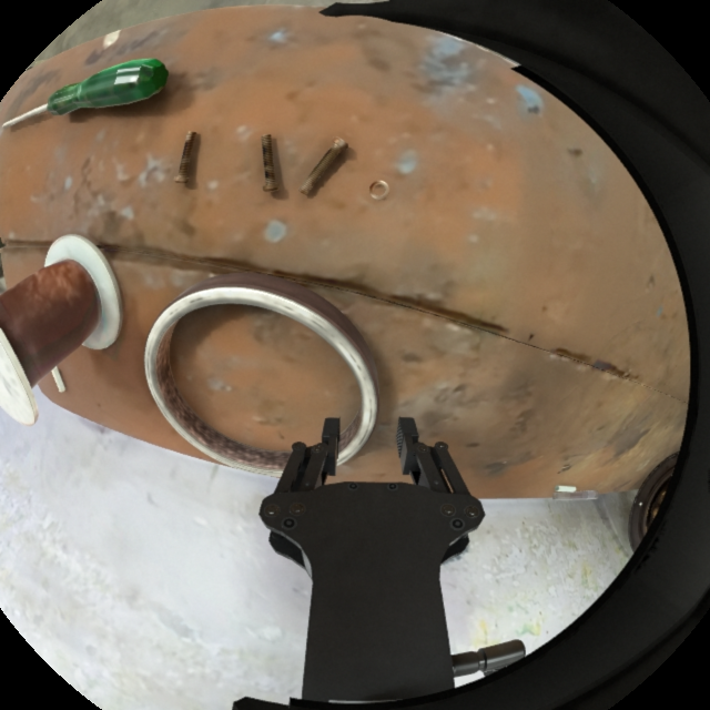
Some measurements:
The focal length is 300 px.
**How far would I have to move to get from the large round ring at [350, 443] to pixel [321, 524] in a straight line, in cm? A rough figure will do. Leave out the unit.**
10

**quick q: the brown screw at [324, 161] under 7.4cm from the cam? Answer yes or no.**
no

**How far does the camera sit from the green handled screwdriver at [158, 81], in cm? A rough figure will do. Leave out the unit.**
8

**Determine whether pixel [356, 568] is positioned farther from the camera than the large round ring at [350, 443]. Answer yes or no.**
no

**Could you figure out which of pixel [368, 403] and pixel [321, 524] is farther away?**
pixel [368, 403]

